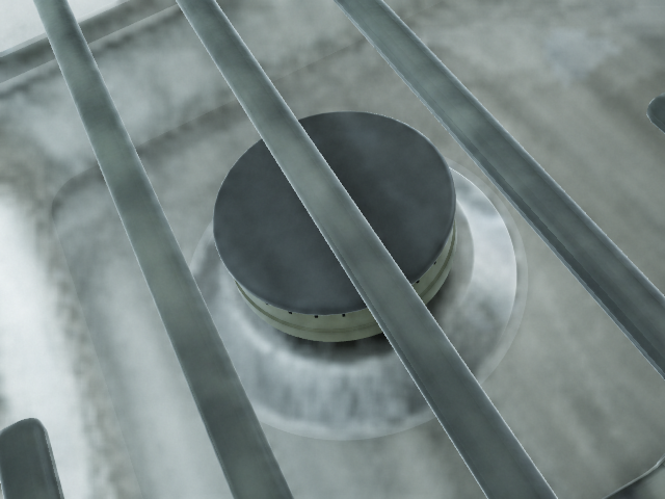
**What is the distance between the camera and the spot at pixel (384, 422)? Tell me briefly.**
In camera coordinates, the spot at pixel (384, 422) has a depth of 17.9 cm.

**What is the distance between the camera and the hob grate located at (406, 326)? Tell me briefly.**
In camera coordinates, the hob grate located at (406, 326) has a depth of 12.1 cm.

**What is the distance between the camera and the spot at pixel (558, 285)? Tell me briefly.**
In camera coordinates, the spot at pixel (558, 285) has a depth of 19.2 cm.

